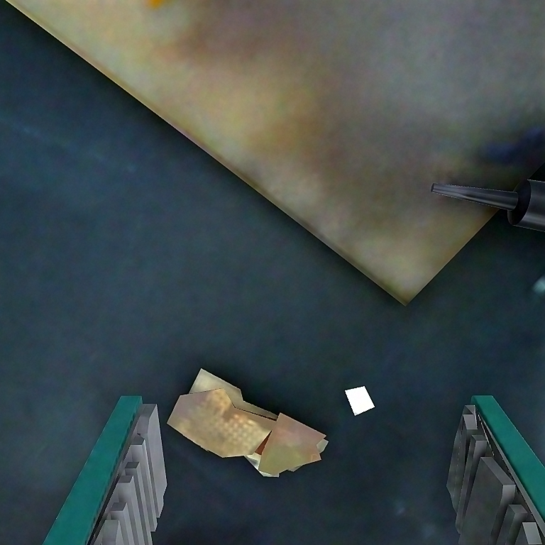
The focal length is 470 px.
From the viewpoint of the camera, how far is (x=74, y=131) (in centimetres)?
12.2

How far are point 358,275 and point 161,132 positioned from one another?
63 mm

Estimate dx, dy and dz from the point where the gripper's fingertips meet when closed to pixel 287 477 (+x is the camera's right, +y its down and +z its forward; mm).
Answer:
(-3, 23, 37)

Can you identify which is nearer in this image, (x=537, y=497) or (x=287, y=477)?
(x=537, y=497)

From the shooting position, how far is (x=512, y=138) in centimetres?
10.9

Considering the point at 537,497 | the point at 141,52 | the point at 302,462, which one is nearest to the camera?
the point at 537,497

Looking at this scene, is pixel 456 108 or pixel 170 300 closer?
pixel 456 108

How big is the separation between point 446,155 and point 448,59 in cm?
2.1

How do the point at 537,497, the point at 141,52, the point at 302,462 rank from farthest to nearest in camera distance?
the point at 302,462, the point at 141,52, the point at 537,497

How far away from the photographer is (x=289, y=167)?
0.364 feet

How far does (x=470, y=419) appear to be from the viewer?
0.090m

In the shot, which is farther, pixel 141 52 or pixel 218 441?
pixel 218 441

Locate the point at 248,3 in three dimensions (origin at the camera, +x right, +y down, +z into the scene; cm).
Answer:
(-0.5, -5.9, 10.2)

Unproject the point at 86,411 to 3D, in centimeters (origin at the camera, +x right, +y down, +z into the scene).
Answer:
(-5.4, 4.1, 13.7)

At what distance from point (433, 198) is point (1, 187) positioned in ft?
0.368

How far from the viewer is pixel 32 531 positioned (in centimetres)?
14.7

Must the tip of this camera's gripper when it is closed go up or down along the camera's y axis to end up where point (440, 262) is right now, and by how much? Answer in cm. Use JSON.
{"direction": "up", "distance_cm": 3.9}

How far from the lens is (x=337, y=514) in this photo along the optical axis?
138 millimetres

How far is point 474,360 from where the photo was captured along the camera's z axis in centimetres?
12.6

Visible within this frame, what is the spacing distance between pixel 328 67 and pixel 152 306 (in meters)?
0.076

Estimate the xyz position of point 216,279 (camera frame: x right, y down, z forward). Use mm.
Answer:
(-15, 2, 127)

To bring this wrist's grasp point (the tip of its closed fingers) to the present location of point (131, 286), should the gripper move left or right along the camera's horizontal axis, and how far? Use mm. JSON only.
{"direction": "left", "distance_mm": 46}

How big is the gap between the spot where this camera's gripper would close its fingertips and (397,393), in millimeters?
40

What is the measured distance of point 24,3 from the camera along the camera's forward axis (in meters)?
0.103

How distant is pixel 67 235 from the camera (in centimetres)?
12.7

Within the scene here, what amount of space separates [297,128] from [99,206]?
5.7cm
